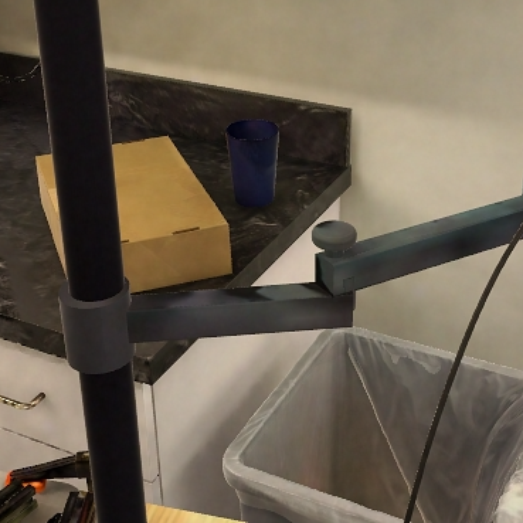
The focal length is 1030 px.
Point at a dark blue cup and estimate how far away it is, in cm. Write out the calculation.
Position in the image: (261, 158)
Edges: (252, 119), (252, 206)
Apparent size = 206 - 119 = 87 px
Physical size ≈ 13.7 cm
Distance from the camera = focal length × physical size / apparent size = 1030 × 13.7 / 87 = 162.2 cm
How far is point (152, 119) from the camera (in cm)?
186.2
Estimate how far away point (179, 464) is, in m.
1.428
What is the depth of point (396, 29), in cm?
157.6
